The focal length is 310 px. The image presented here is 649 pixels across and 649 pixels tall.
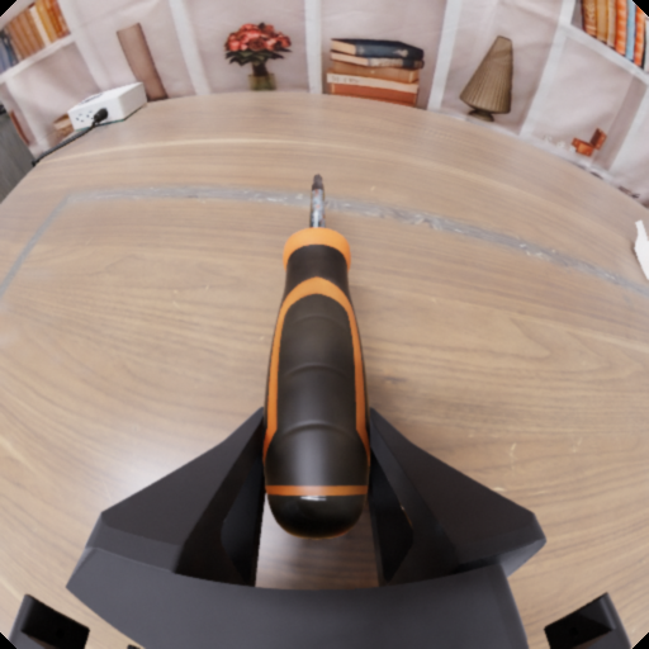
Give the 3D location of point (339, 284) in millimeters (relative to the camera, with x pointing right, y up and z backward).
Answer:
(6, 16, -121)

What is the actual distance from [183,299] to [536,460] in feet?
0.79

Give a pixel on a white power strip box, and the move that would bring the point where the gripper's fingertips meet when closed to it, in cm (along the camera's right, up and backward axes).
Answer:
(90,113), offset (-38.7, 38.8, -20.8)

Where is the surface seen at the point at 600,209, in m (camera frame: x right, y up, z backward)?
(0.376, 0.157, -0.280)

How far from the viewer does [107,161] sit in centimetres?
27.7

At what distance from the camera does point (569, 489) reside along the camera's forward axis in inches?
5.02

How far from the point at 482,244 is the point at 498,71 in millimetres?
299

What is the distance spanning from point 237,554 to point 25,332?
0.24m

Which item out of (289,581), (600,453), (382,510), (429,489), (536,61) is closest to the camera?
(429,489)

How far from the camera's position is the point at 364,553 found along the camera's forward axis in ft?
0.39

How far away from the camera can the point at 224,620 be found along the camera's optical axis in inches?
1.04

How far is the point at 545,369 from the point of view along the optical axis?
16.7 centimetres

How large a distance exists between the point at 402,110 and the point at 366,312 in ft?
1.11

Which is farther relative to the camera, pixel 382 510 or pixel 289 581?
pixel 289 581

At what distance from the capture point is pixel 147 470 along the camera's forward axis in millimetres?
131

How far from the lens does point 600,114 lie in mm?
252

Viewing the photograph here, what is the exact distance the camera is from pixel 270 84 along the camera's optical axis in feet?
1.17

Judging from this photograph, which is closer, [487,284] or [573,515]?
[573,515]
